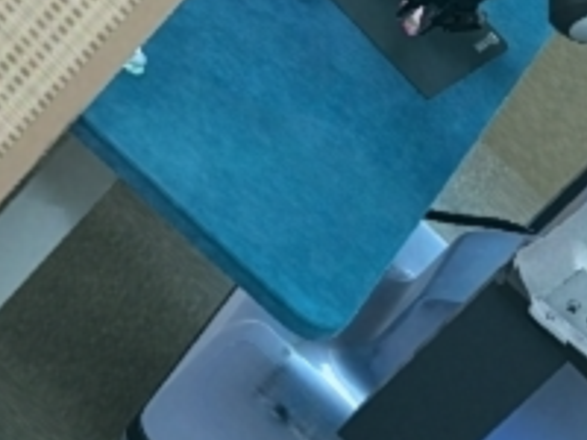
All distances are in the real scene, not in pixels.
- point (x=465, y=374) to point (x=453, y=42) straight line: 0.5 metres
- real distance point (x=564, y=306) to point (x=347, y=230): 0.3 metres
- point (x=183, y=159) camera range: 3.9 metres
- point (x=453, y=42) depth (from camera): 4.6 metres
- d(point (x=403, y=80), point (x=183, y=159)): 0.6 metres
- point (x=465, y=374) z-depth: 4.3 metres
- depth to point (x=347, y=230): 4.1 metres
